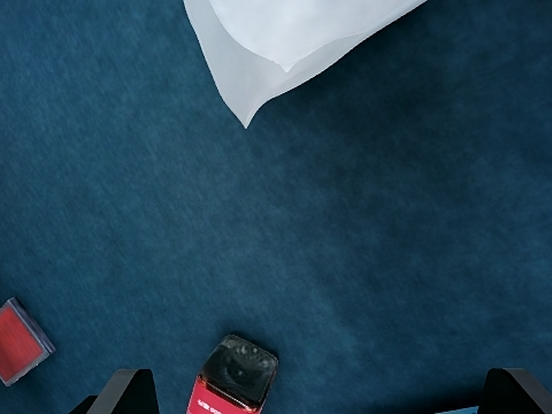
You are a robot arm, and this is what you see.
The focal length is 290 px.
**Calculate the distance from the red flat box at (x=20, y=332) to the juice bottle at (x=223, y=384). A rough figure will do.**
Close to 31 cm.

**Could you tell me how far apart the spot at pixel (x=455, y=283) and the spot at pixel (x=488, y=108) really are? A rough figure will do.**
I'd say 12 cm.

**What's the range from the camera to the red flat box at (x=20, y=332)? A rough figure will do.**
Roughly 37 cm.

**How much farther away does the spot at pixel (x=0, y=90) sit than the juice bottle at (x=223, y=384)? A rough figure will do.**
About 8 cm further away.

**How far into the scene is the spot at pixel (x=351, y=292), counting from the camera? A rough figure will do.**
23 cm.

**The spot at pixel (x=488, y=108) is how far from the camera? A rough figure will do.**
Roughly 17 cm from the viewpoint.

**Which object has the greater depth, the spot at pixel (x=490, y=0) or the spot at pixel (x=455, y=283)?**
I'd go with the spot at pixel (x=455, y=283).

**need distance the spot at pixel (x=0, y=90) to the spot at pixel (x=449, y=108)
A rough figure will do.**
~41 cm

